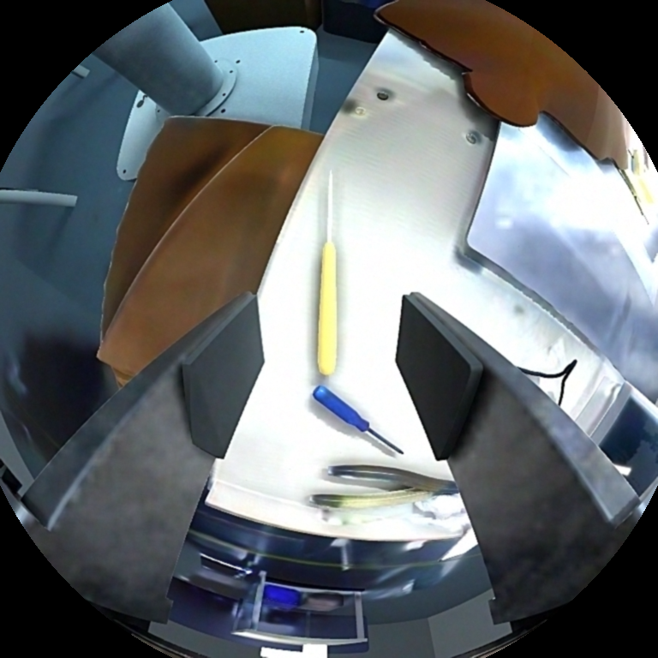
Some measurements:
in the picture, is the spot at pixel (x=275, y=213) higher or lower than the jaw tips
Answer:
higher
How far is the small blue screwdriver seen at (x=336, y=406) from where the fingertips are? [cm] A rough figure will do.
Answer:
approximately 9 cm
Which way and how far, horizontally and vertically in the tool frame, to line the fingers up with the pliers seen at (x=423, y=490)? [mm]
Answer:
right by 91 mm, then down by 183 mm
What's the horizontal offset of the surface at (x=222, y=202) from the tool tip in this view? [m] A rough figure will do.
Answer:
left by 0.10 m
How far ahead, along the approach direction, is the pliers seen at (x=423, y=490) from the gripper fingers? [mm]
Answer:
approximately 34 mm
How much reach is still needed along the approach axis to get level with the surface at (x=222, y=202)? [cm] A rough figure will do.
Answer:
approximately 15 cm
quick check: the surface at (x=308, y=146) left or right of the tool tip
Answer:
left
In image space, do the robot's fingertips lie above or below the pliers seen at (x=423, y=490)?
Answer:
above
